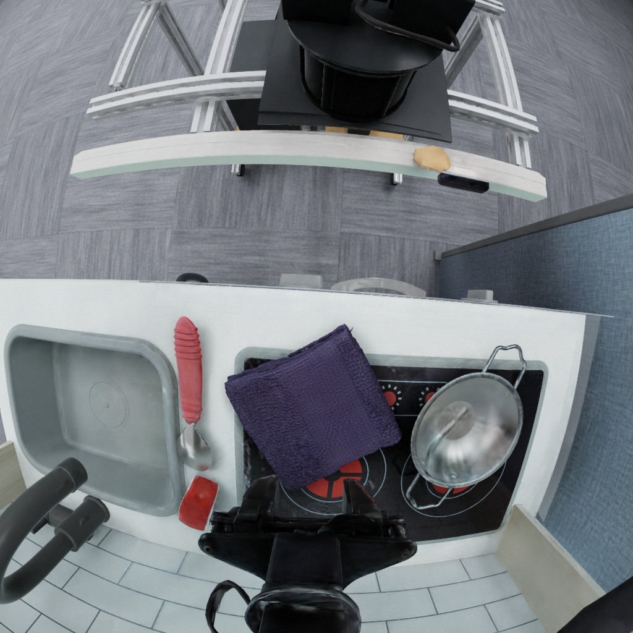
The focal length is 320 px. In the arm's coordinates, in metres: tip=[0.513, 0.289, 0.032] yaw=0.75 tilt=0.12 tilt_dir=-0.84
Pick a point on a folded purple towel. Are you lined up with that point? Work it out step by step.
Folded purple towel: pixel (335, 426)
Going straight down, the gripper lands at: (311, 459)
Offset right in the image: about 0.017 m
Offset up in the image: about 0.027 m
Image right, in the arm's axes = (cos(yaw), sin(yaw)) = (cos(0.75), sin(0.75)) = (0.732, 0.682)
Image up, in the arm's axes = (-sin(yaw), cos(yaw)) = (-0.682, 0.732)
Move = offset right * image right + offset up * image up = 0.017 * (0.732, 0.682) + 0.027 * (-0.682, 0.732) = (-0.006, 0.031) m
Goal = tip + move = (0.513, 0.289) + (-0.006, 0.031) = (0.507, 0.320) m
Distance to move = sqrt((-0.006)^2 + 0.031^2) = 0.032 m
Lined up (within 0.02 m)? 0.032 >= 0.02, so no
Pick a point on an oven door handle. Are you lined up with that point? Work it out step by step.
Oven door handle: pixel (410, 290)
Going straight down, the gripper lands at: (311, 459)
Offset right in the image: about 0.120 m
Offset up in the image: about 0.127 m
Image right, in the arm's axes = (cos(yaw), sin(yaw)) = (cos(0.75), sin(0.75)) = (0.732, 0.682)
Image up, in the arm's axes = (-sin(yaw), cos(yaw)) = (-0.682, 0.732)
Move = offset right * image right + offset up * image up = 0.120 * (0.732, 0.682) + 0.127 * (-0.682, 0.732) = (0.001, 0.175) m
Goal = tip + move = (0.513, 0.289) + (0.001, 0.175) = (0.514, 0.464) m
Distance to move = sqrt(0.001^2 + 0.175^2) = 0.175 m
Lined up (within 0.02 m)? 0.175 >= 0.02, so no
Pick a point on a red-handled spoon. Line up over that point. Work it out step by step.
Red-handled spoon: pixel (192, 406)
Going straight down, the gripper lands at: (311, 459)
Offset right in the image: about -0.096 m
Offset up in the image: about 0.035 m
Image right, in the arm's axes = (cos(yaw), sin(yaw)) = (cos(0.75), sin(0.75)) = (0.732, 0.682)
Image up, in the arm's axes = (-sin(yaw), cos(yaw)) = (-0.682, 0.732)
Move = offset right * image right + offset up * image up = -0.096 * (0.732, 0.682) + 0.035 * (-0.682, 0.732) = (-0.094, -0.040) m
Goal = tip + move = (0.513, 0.289) + (-0.094, -0.040) = (0.419, 0.249) m
Distance to move = sqrt((-0.094)^2 + (-0.040)^2) = 0.102 m
Lined up already (within 0.02 m)? 0.102 >= 0.02, so no
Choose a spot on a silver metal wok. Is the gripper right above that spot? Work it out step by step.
Silver metal wok: pixel (480, 437)
Going straight down, the gripper lands at: (311, 459)
Offset right in the image: about 0.145 m
Offset up in the image: about 0.000 m
Image right, in the arm's axes = (cos(yaw), sin(yaw)) = (cos(0.75), sin(0.75)) = (0.732, 0.682)
Image up, in the arm's axes = (-sin(yaw), cos(yaw)) = (-0.682, 0.732)
Move = offset right * image right + offset up * image up = 0.145 * (0.732, 0.682) + 0.000 * (-0.682, 0.732) = (0.106, 0.099) m
Goal = tip + move = (0.513, 0.289) + (0.106, 0.099) = (0.619, 0.388) m
Distance to move = sqrt(0.106^2 + 0.099^2) = 0.145 m
Lined up (within 0.02 m)? 0.145 >= 0.02, so no
